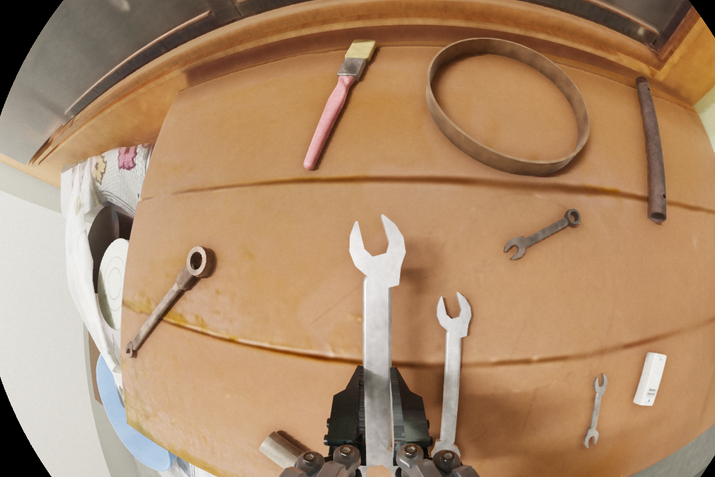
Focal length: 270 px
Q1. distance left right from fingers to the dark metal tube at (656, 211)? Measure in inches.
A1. Right 10 in

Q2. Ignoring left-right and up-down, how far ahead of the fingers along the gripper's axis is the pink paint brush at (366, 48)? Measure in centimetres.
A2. 15 cm

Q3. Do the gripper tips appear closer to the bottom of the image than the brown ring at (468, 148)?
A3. Yes

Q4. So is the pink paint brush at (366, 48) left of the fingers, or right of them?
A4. Left

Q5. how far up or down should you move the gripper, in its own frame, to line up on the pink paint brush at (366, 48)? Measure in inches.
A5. Up 10 in

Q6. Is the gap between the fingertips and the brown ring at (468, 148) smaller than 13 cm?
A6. No

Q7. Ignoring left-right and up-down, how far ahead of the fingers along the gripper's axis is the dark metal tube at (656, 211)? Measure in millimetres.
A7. 32 mm

